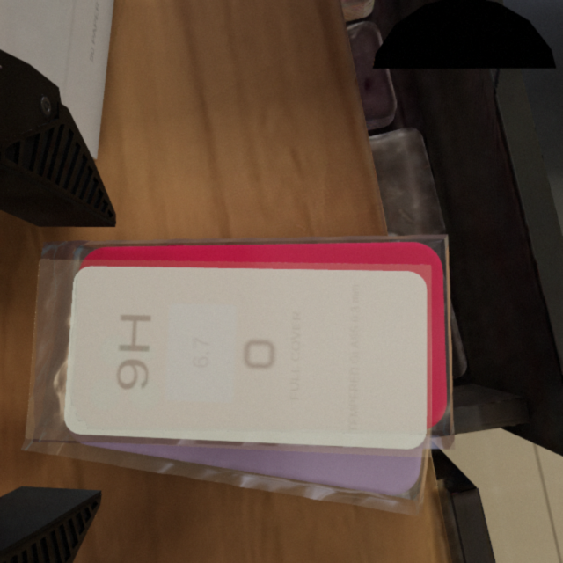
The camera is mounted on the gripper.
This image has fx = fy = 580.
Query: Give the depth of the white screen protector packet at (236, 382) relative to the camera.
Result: 247 mm
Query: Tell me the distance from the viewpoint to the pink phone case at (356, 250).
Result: 249 mm
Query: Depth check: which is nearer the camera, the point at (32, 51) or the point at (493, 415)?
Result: the point at (32, 51)
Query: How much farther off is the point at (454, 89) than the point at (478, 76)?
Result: 47 mm
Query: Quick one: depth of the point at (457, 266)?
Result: 412 mm
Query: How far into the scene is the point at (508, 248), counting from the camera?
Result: 300 mm
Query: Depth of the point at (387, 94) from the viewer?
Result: 425 mm
